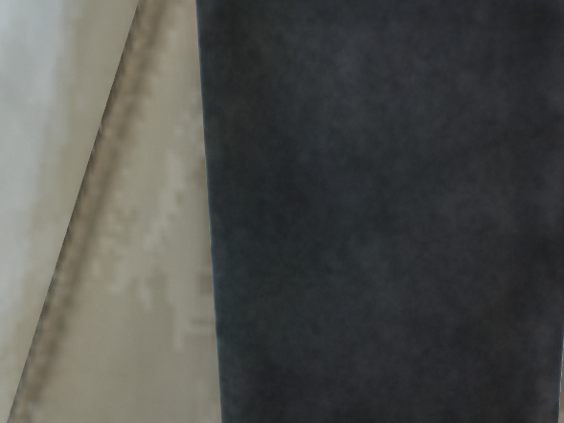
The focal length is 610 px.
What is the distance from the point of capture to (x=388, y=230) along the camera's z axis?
0.265ft

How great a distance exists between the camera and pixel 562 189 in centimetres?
7.6

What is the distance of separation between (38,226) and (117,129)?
24 mm

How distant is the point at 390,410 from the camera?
82 millimetres

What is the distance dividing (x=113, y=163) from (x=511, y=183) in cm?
8.3

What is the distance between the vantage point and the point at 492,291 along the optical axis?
7.8 centimetres

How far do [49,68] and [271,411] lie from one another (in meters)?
0.063

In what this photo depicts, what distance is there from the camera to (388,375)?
0.082m

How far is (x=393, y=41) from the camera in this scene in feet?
0.260

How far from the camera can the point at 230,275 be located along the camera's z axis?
3.36 inches

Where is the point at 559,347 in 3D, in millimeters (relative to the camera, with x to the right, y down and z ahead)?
(38, 18, 78)

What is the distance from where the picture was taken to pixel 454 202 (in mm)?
79

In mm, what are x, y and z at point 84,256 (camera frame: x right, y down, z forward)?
(-39, 10, 137)

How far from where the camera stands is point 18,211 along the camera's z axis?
0.115 meters

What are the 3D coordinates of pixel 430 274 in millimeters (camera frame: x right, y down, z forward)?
(20, 8, 80)

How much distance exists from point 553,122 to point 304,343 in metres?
0.044
